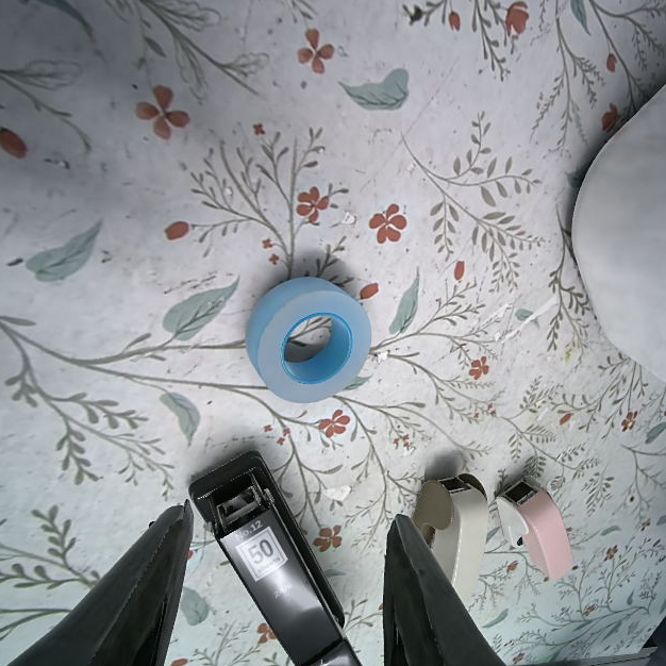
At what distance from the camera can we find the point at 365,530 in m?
0.265

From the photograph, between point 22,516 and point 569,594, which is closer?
point 22,516

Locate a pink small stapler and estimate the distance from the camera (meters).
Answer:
(535, 512), 0.286 meters

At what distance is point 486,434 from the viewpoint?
0.281 metres

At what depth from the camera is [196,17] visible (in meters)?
0.138

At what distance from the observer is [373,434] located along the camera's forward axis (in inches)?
9.39

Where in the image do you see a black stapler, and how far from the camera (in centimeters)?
(268, 560), 18.5 centimeters

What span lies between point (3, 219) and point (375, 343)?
5.72 inches

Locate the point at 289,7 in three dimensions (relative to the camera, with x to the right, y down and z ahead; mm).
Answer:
(-14, -103, 148)

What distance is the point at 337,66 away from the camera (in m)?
0.161

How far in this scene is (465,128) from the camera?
193mm

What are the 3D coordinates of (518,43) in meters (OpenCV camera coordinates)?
(0.075, -0.118, 0.188)

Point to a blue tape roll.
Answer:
[337, 354]

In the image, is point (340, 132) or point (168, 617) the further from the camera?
point (340, 132)

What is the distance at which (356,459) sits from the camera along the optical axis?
240 millimetres

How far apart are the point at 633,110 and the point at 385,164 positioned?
0.472 ft

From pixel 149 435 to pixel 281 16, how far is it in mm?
156

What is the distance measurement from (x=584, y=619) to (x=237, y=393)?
481mm

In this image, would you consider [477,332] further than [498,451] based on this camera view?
No

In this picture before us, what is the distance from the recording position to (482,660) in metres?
0.060
